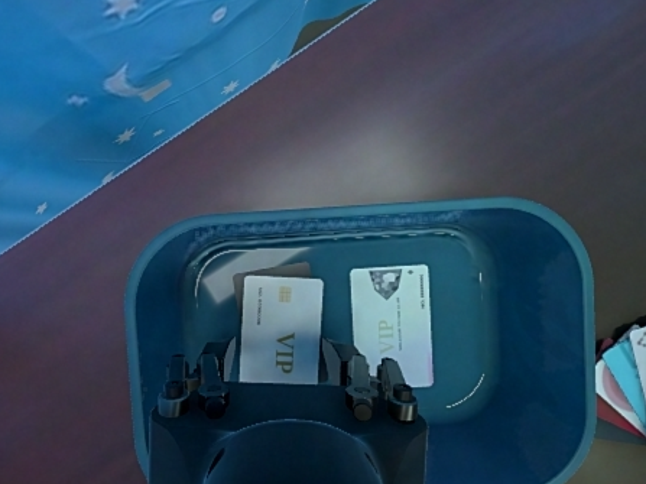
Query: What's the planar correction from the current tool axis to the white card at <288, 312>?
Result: 0.7cm right, then 1.7cm up.
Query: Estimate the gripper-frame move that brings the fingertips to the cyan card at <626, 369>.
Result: 24.3cm right, then 2.3cm down, then 0.9cm forward.
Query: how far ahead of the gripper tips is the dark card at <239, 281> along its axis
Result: 1.1cm.
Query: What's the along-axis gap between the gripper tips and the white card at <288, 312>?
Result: 0.8cm.
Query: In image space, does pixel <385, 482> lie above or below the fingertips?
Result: Below.
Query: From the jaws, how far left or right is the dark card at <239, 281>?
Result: 2.7cm left.
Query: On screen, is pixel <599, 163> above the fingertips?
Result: Yes.
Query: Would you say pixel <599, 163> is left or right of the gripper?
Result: Right.
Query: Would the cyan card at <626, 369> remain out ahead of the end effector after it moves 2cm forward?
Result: No.
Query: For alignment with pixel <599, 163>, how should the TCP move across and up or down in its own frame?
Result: 22.9cm right, then 12.1cm up.
